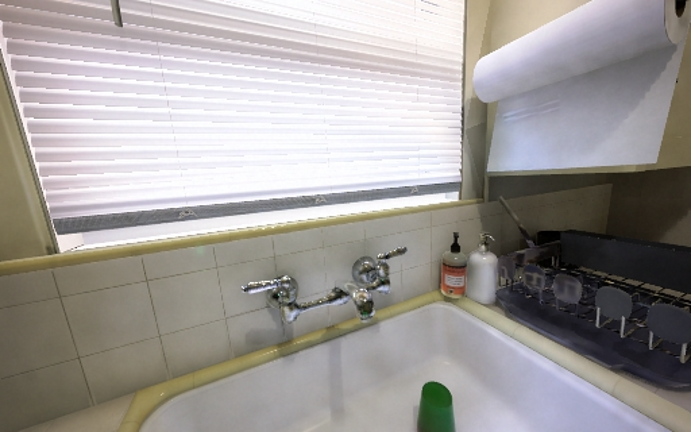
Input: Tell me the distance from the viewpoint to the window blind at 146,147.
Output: 383 millimetres
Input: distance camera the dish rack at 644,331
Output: 470 millimetres
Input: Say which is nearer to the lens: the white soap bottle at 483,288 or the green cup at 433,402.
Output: the green cup
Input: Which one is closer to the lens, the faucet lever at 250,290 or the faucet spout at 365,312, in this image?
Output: the faucet spout
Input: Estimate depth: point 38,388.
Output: 356 millimetres
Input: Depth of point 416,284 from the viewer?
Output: 655 millimetres
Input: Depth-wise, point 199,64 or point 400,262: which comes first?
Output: point 199,64
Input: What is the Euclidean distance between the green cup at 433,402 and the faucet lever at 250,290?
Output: 410 millimetres
